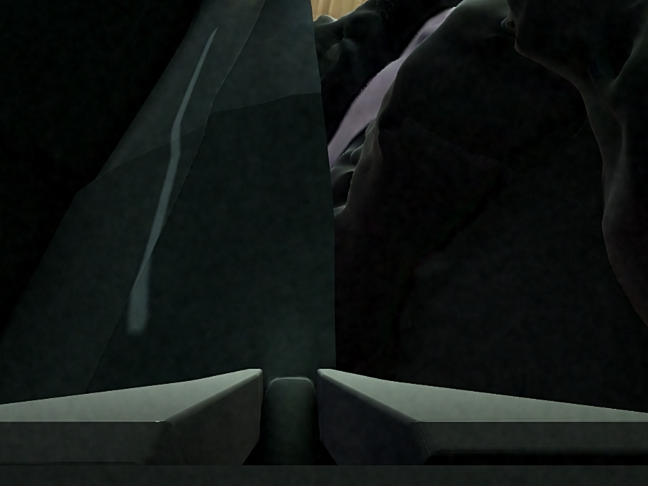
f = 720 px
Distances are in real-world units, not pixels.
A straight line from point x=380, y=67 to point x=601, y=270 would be 11.1 in long.
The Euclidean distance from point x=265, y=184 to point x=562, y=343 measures 6.2 in.
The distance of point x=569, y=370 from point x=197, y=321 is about 6.3 in.
